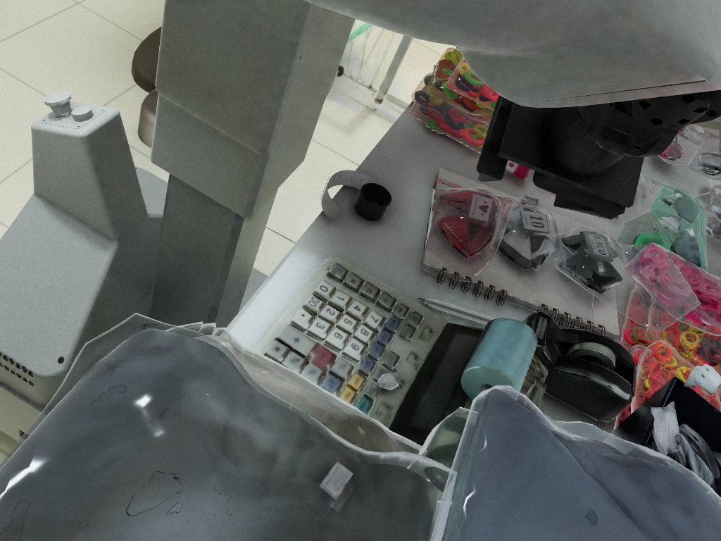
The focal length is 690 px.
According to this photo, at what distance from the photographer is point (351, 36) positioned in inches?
98.76

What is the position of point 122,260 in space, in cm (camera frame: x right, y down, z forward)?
(-39.6, -1.7, 114.4)

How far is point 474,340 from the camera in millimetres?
561

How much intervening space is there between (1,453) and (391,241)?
105.1 cm

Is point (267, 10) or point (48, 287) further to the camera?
point (48, 287)

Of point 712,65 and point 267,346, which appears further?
point 267,346

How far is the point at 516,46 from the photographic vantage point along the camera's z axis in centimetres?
23.8

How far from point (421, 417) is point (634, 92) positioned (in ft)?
0.949

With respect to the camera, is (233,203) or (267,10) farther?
(233,203)

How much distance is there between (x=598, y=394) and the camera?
580mm

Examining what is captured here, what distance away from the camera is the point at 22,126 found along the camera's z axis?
6.090 feet

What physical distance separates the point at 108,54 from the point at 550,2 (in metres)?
2.201

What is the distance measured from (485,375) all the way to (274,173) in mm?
486

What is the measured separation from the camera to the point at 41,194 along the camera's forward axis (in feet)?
3.680

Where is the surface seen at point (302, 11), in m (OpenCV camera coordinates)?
(-0.056, -0.251, 0.667)

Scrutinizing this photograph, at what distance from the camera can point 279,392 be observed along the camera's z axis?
42.8 cm

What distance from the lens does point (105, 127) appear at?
1.031 meters
